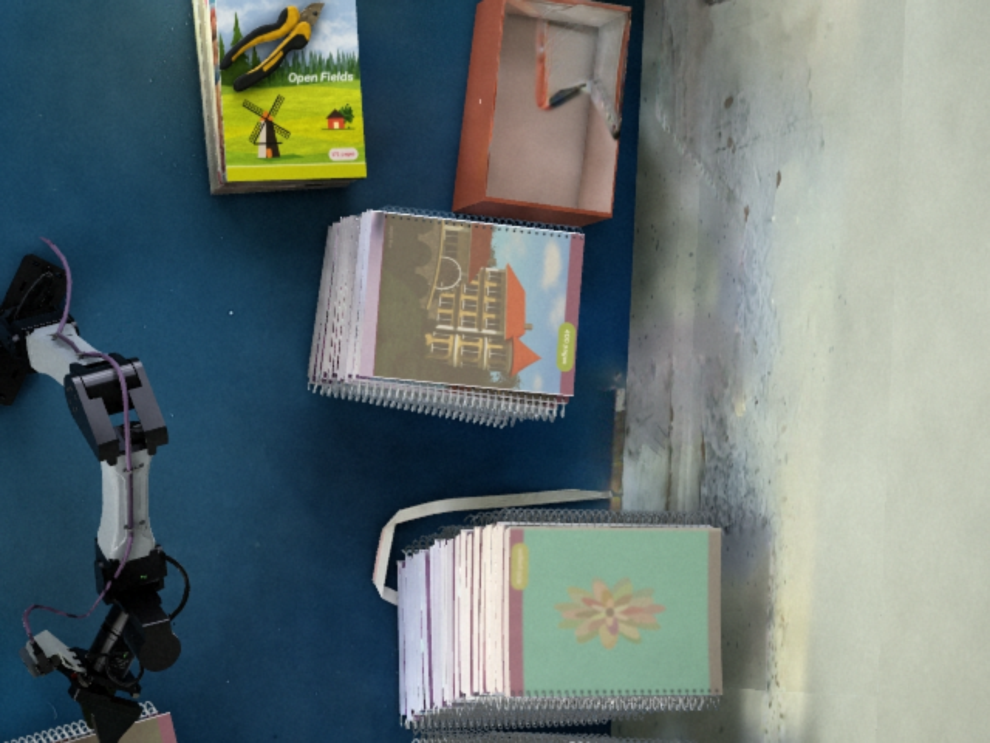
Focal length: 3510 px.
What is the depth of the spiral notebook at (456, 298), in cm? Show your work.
Real size: about 29.8 cm
Opposite edges: (360, 289), (578, 310)
Apparent size = sqrt((578 - 360)^2 + (310 - 289)^2) = 219 px
Depth = focal length * real size / apparent size = 3510 * 29.8 / 219 = 477.6 cm
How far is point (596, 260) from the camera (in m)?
5.008
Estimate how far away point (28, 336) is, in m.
4.522
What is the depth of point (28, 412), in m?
4.695
